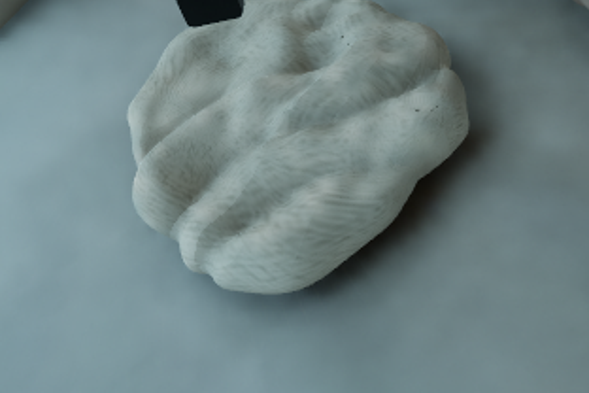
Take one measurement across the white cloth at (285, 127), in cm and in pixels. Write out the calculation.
Actual size ~ 15.0 cm
Edges: (173, 239), (398, 15)
Apparent size = sqrt((398 - 173)**2 + (239 - 15)**2) = 317 px
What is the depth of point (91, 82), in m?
0.436
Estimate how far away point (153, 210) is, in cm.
31.5
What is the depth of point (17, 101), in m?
0.445
